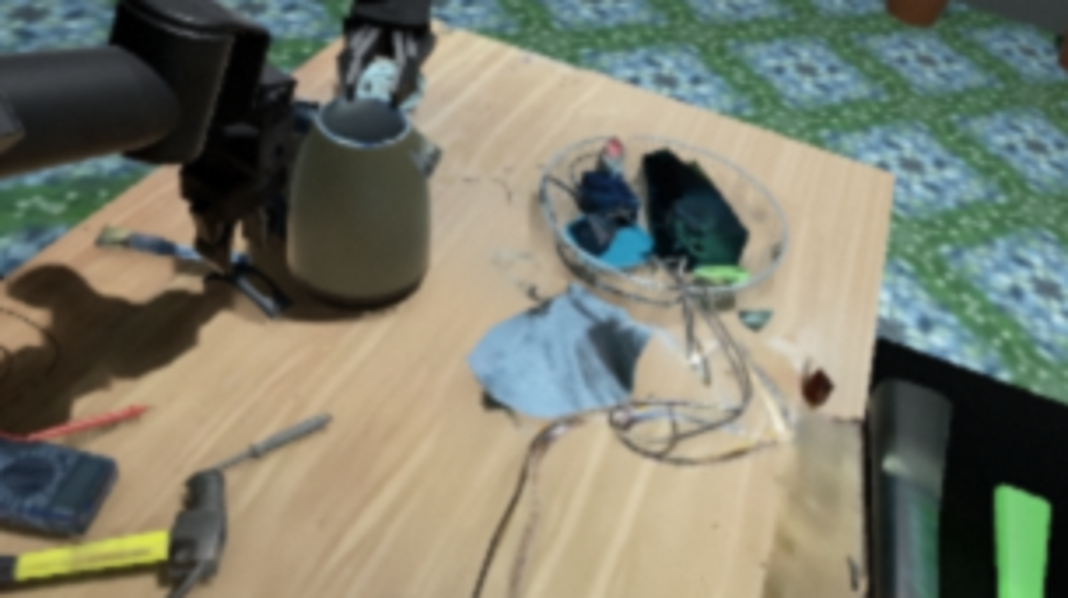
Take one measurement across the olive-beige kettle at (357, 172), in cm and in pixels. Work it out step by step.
Physical size ≈ 22.8 cm
Edges: (340, 311), (367, 95)
Apparent size = √((367 − 340)² + (311 − 95)²) = 218 px
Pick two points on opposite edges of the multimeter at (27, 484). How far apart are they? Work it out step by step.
Physical size ≈ 7.0 cm
Edges: (19, 524), (36, 440)
Apparent size = √((36 − 19)² + (524 − 440)²) = 86 px
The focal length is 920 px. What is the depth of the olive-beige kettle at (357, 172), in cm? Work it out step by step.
Depth = focal length × physical size ÷ apparent size = 920 × 22.8 ÷ 218 = 96.2 cm
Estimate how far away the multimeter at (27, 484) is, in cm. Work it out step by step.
Depth = focal length × physical size ÷ apparent size = 920 × 7.0 ÷ 86 = 74.9 cm
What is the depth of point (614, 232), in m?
1.122
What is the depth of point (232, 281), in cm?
94.1
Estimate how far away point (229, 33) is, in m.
0.677
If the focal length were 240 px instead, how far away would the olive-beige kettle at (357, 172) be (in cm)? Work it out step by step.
Depth = focal length × physical size ÷ apparent size = 240 × 22.8 ÷ 218 = 25.1 cm
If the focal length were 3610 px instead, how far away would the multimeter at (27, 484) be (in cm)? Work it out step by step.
Depth = focal length × physical size ÷ apparent size = 3610 × 7.0 ÷ 86 = 293.8 cm
